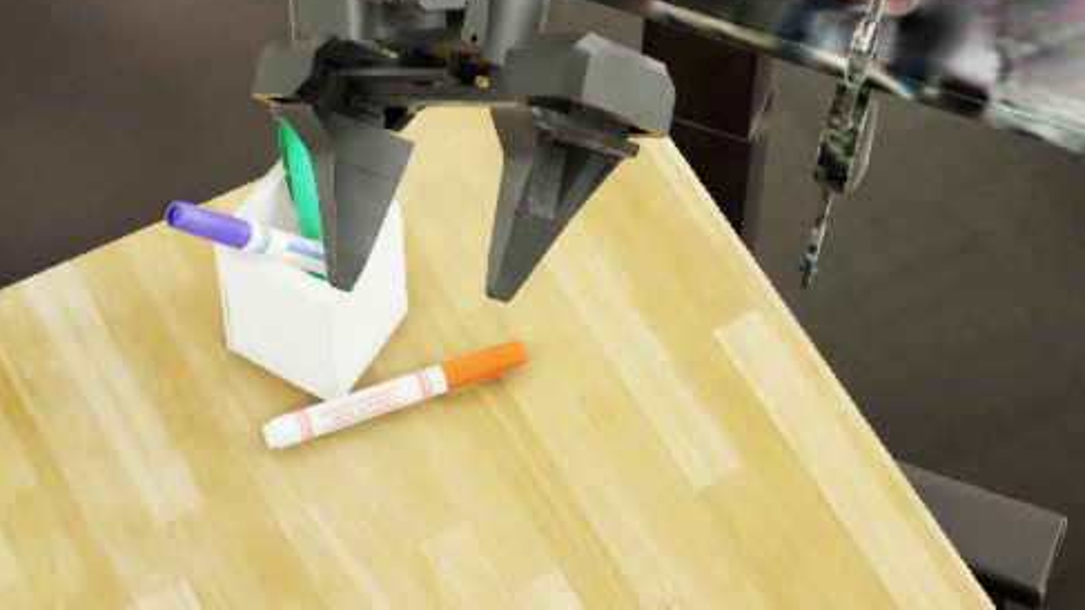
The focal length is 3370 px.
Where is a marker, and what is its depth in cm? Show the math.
Pixel: (346, 412)
Opposite edges: (265, 437), (445, 377)
Size in pixels = sqrt((445 - 265)**2 + (437 - 377)**2) = 190 px
Actual size ~ 9.4 cm
Depth = focal length * actual size / size in pixels = 3370 * 9.4 / 190 = 166.7 cm
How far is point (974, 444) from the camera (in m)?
2.546
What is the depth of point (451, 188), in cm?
175.8
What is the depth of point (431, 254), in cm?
173.4
